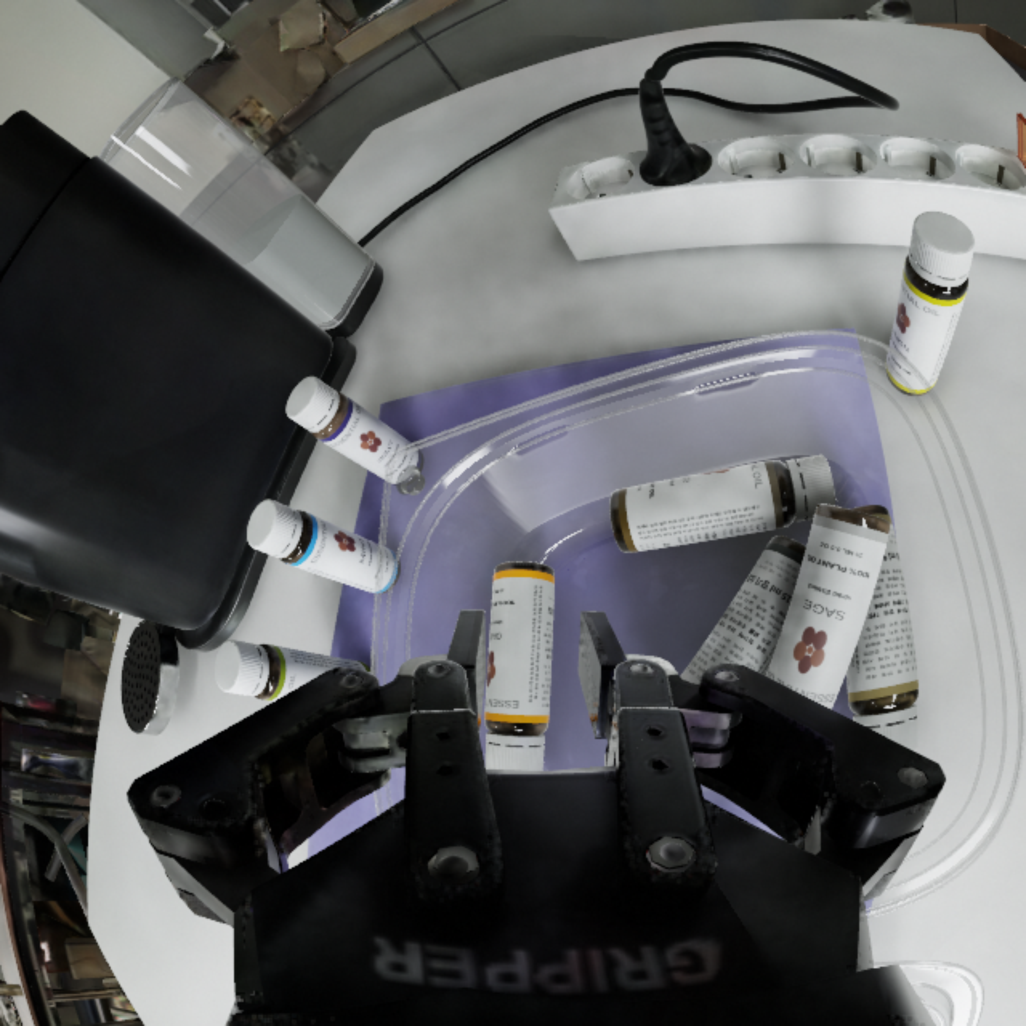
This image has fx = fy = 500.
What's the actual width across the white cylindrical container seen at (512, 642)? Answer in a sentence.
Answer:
The real width of the white cylindrical container seen at (512, 642) is roughly 2.2cm.
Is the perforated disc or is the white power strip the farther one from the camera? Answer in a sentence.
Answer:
Comparing the white power strip and the perforated disc, the more distant object is the perforated disc.
